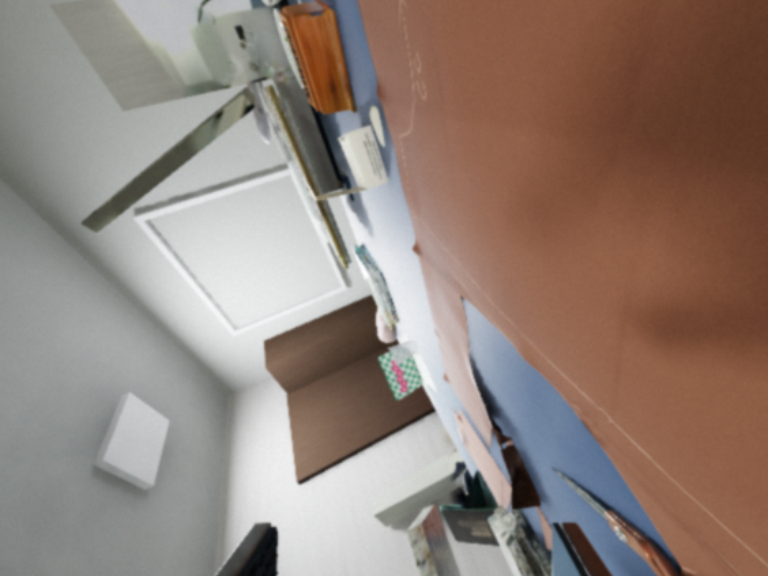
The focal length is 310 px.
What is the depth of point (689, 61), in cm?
10.8
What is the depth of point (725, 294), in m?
0.13
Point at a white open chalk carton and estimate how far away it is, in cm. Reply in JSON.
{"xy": [354, 142], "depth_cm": 50.4}
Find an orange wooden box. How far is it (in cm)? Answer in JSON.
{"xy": [323, 48], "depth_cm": 46.6}
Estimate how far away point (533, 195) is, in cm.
21.1
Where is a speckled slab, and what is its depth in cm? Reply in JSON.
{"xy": [503, 534], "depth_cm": 62.0}
